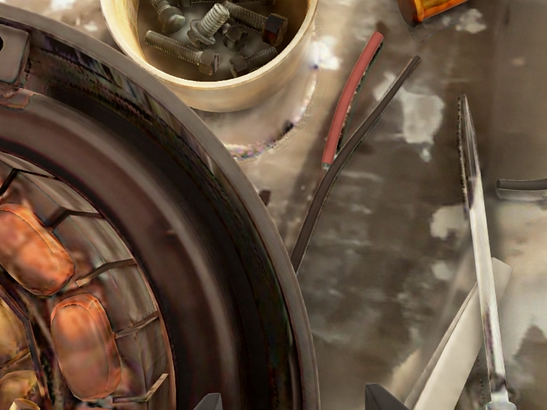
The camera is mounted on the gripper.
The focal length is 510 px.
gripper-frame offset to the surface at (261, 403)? Measured from the fingertips in gripper coordinates, the surface at (261, 403) lies 7 mm left, 11 mm down and 15 mm forward.
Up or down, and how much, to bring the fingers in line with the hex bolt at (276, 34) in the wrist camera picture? The up/down offset of the hex bolt at (276, 34) from the tool axis, in the gripper frame, is 77 mm up.
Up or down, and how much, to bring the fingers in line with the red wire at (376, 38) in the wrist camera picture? The up/down offset of the red wire at (376, 38) from the tool axis, in the gripper frame, is 76 mm up.
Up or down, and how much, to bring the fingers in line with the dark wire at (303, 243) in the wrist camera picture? The up/down offset of the dark wire at (303, 243) from the tool axis, in the gripper frame, is 15 mm up.
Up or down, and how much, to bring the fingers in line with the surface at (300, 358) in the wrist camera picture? The up/down offset of the surface at (300, 358) from the tool axis, in the gripper frame, is 10 mm up.
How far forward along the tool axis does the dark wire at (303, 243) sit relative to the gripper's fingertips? The along-axis distance from the fingertips to the dark wire at (303, 243) works out to 57 mm.
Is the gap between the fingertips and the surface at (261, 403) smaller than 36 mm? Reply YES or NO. YES.
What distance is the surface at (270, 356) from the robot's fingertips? Right now, the surface at (270, 356) is 19 mm from the gripper tips.
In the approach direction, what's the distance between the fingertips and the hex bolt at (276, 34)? The approach depth from the fingertips to the hex bolt at (276, 34) is about 73 mm.
